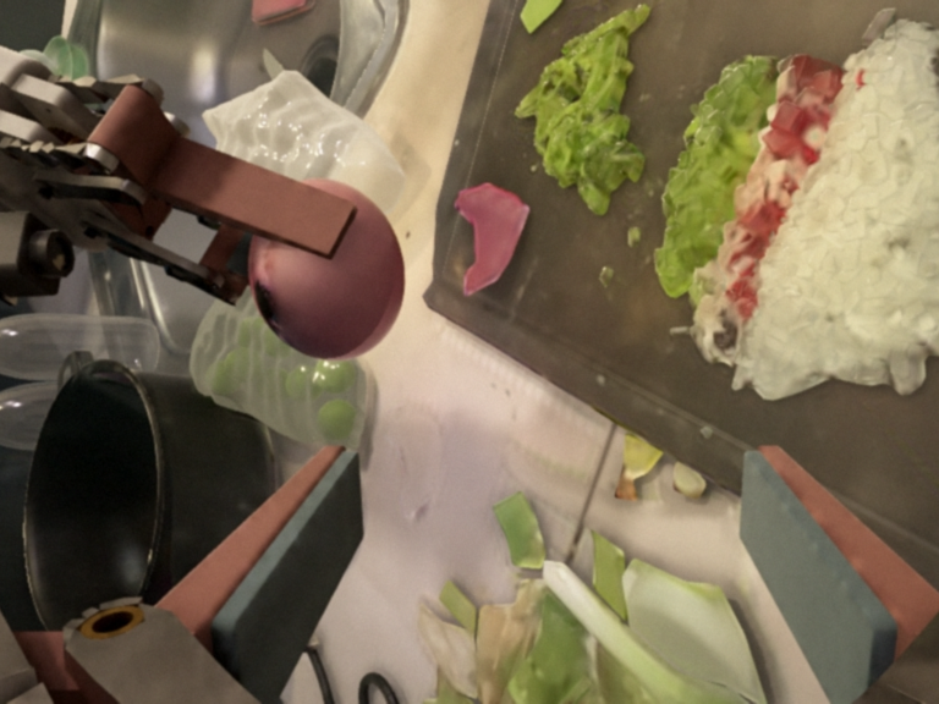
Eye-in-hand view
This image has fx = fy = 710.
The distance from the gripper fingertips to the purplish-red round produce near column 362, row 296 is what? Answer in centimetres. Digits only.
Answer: 10.9
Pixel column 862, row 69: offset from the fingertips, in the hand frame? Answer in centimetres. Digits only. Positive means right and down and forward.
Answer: [9.8, -9.8, 8.6]
